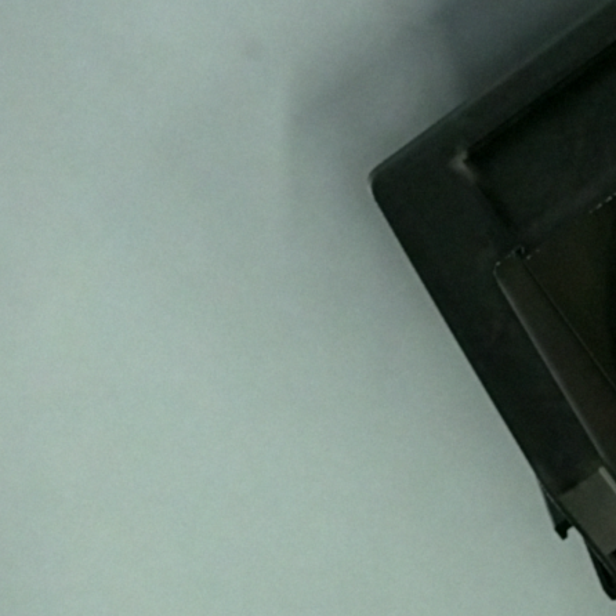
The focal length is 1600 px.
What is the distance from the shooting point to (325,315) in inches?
11.77

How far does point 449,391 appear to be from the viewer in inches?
11.98

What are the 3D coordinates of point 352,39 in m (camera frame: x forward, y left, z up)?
(0.283, -0.008, 0.047)

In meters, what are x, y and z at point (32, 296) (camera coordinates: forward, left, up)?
(0.297, 0.050, 0.002)

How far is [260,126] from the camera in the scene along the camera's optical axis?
0.943 ft

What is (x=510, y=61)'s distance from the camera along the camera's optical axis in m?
0.284

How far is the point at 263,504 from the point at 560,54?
10.9cm

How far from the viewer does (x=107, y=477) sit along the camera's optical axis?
1.012 feet

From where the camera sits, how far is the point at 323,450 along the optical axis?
1.010 feet

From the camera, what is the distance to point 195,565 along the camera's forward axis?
31.5 centimetres

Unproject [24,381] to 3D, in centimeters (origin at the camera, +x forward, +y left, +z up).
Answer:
(30.2, 5.3, -1.4)

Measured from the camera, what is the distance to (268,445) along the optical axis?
0.307 meters

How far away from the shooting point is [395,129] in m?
0.288
